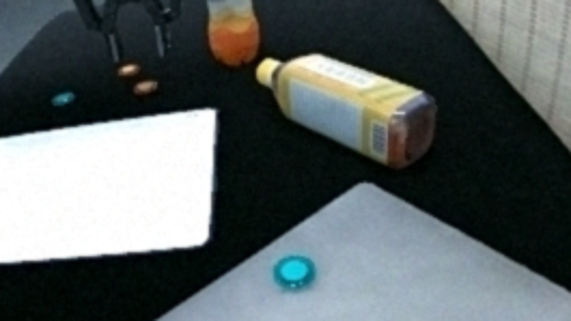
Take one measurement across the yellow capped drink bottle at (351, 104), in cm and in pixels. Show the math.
True size ≈ 7.2 cm
Edges: (336, 139), (367, 71)
Size in the image = √((367 - 336)² + (139 - 71)²) = 75 px
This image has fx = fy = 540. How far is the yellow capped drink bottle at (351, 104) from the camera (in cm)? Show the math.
Depth = focal length × true size / size in the image = 540 × 7.2 / 75 = 51.8 cm
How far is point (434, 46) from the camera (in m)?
0.706
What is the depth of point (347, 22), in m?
0.793
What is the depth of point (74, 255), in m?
0.420
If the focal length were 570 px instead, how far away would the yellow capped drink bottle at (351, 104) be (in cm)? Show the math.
Depth = focal length × true size / size in the image = 570 × 7.2 / 75 = 54.7 cm
